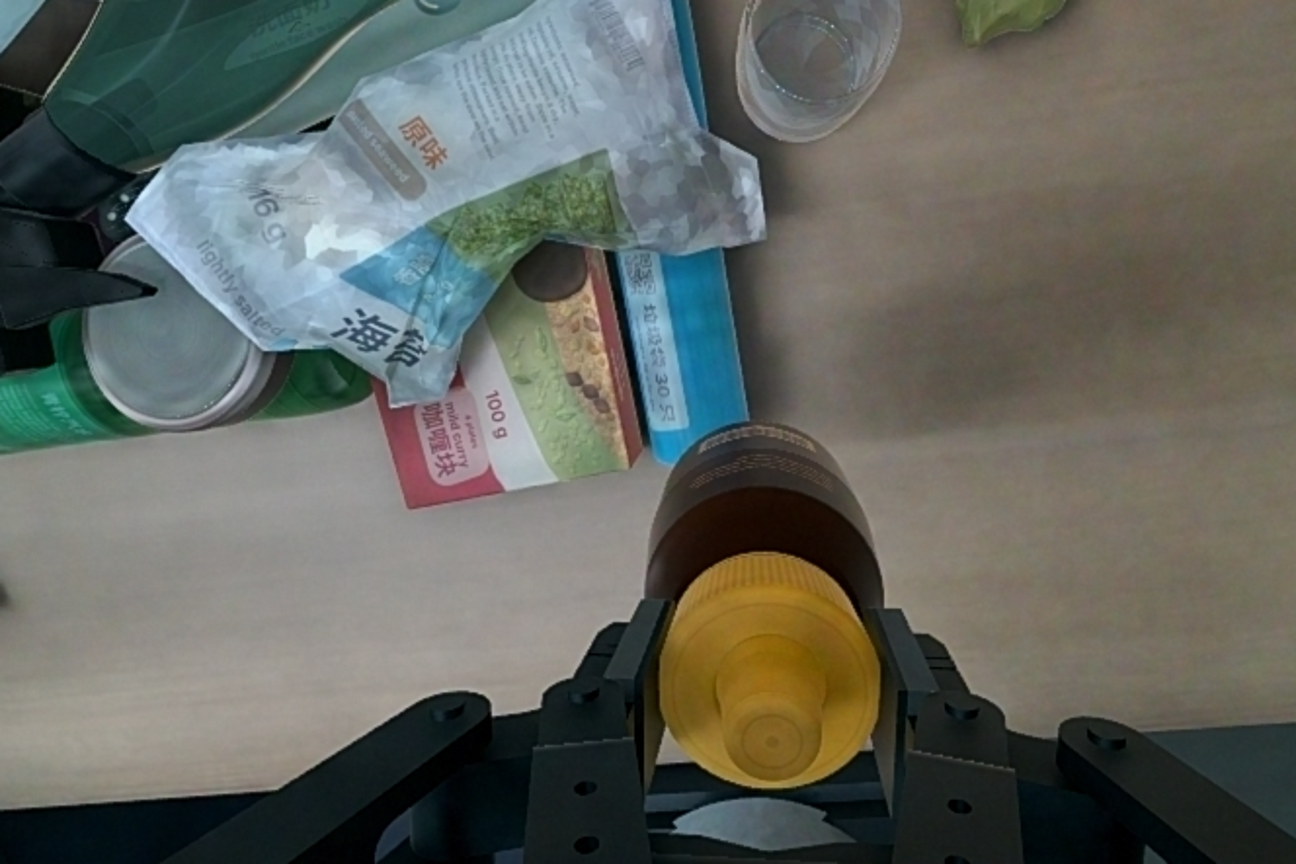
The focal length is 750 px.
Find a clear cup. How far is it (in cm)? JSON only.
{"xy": [801, 67], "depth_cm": 29.1}
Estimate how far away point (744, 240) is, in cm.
27.8
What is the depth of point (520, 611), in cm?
36.0
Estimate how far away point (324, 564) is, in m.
0.361
